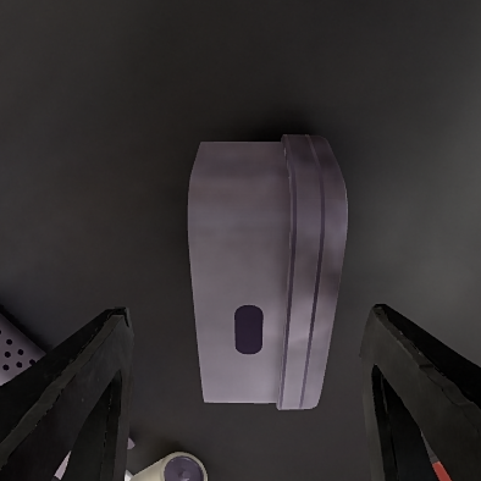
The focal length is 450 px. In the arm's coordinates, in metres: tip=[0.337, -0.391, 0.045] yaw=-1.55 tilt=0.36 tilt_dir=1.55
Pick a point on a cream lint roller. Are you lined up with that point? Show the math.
Cream lint roller: at (172, 473)
Going straight down, the gripper lands at: (252, 320)
Error right in the picture ≈ -0.055 m
Error up in the picture ≈ -0.160 m
Picture right, in the arm's axes = (cos(yaw), sin(yaw)) = (cos(-1.55), sin(-1.55)) = (0.021, -1.000)
Picture up, in the arm's axes = (-sin(yaw), cos(yaw)) = (1.000, 0.021)
Move = error right × picture right + error up × picture up = -0.055 × (0.021, -1.000) + (-0.160) × (1.000, 0.021) = (-0.161, 0.052) m
Target = tip + move = (0.337, -0.391) + (-0.161, 0.052) = (0.176, -0.339) m
Length of the move = √((-0.161)² + 0.052²) = 0.169 m
Lined up (within 0.02 m)? 0.169 ≥ 0.02, so no
